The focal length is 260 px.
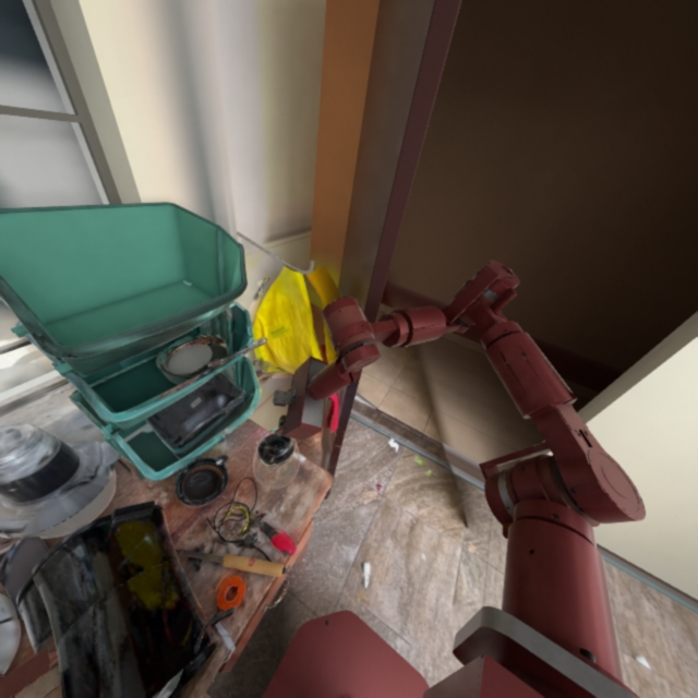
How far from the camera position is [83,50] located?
432 mm

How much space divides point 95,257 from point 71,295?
0.284 feet

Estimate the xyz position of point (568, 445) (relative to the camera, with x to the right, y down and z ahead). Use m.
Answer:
(0.291, 0.128, 0.341)

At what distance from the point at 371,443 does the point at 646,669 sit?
4.976ft

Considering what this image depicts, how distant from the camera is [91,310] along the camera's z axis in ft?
1.78

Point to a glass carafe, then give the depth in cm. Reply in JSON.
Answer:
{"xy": [274, 476], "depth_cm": 64.8}

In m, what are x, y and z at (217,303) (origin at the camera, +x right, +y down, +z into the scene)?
(-0.268, -0.092, 0.525)

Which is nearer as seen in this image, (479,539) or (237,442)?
(237,442)

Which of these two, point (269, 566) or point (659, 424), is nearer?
point (269, 566)

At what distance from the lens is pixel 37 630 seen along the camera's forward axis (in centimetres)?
39.3

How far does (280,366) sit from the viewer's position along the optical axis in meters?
1.09

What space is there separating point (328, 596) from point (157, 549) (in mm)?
1020

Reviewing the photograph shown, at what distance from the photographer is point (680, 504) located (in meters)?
1.11

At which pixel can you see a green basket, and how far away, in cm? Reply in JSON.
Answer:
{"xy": [164, 274], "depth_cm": 64.5}

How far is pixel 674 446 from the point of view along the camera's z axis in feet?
3.32

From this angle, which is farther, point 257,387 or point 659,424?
point 659,424

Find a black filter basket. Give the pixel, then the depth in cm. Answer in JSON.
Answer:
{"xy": [213, 473], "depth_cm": 66.8}

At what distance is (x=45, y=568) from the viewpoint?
1.341ft

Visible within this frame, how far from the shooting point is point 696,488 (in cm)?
104.8

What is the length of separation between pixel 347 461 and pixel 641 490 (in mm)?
1414
